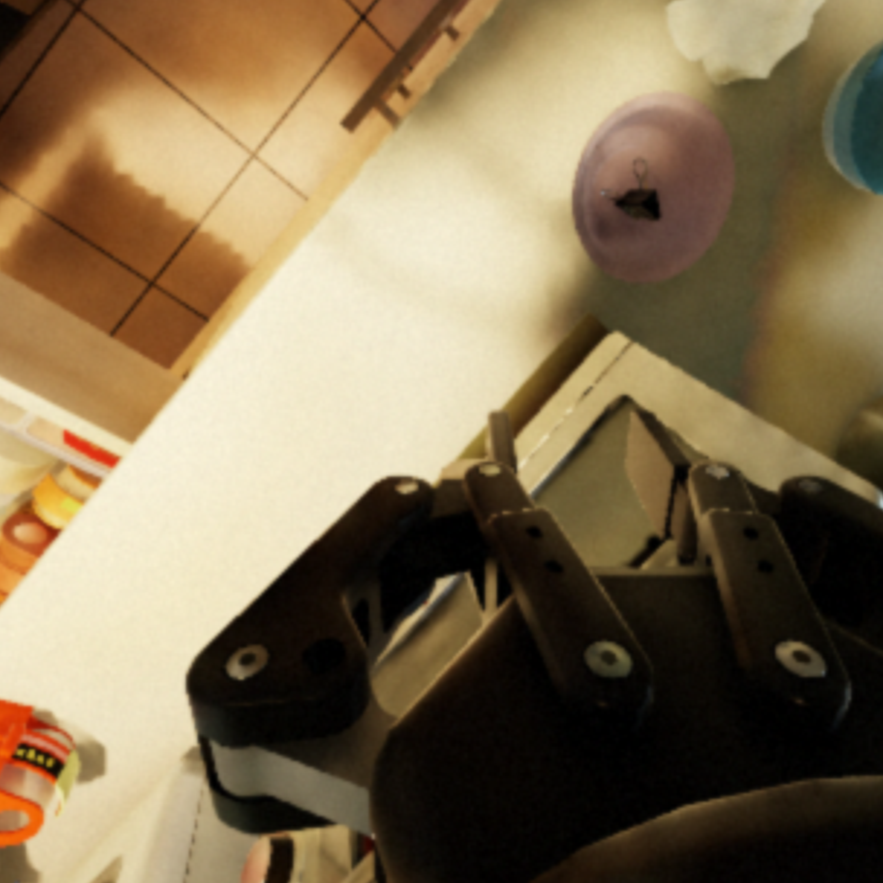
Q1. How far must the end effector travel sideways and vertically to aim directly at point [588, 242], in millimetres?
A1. 45 to the right, 39 up

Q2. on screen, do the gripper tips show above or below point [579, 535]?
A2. above

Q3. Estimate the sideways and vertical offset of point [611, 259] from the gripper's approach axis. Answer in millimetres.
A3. 63 to the right, 26 up

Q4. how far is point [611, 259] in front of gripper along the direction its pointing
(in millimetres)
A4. 219

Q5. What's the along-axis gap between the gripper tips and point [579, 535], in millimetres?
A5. 105

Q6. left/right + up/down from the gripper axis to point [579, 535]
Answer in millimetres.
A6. 28 to the right, 114 down

